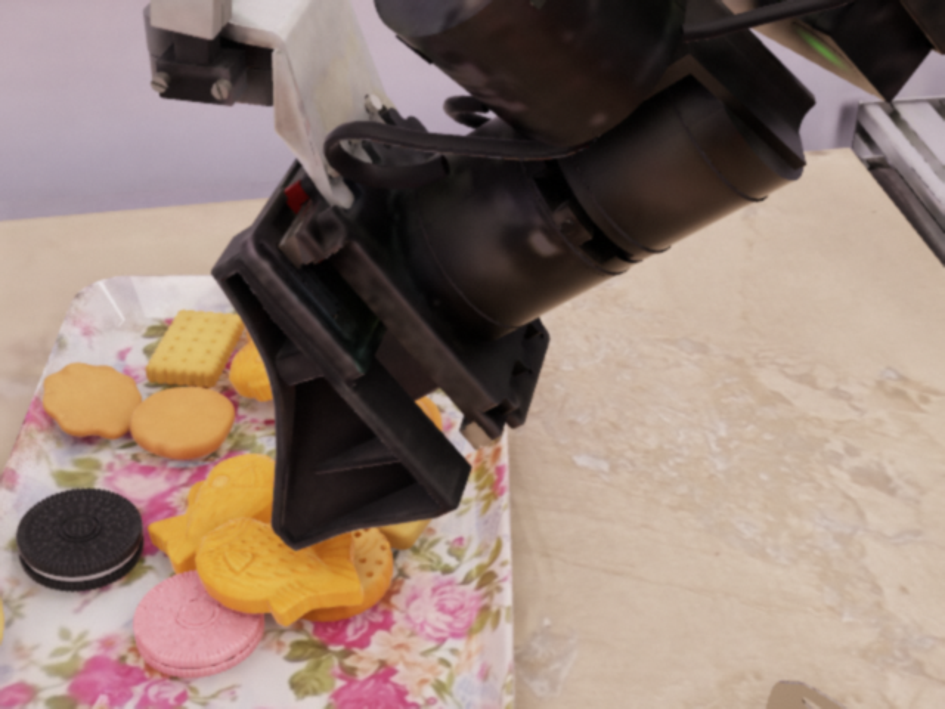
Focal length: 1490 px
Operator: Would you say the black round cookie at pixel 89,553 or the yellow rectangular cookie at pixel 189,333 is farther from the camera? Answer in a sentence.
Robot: I'd go with the yellow rectangular cookie.
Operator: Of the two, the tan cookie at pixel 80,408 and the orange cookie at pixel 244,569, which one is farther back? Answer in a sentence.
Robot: I think the tan cookie.
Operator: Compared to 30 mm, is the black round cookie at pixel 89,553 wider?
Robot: yes
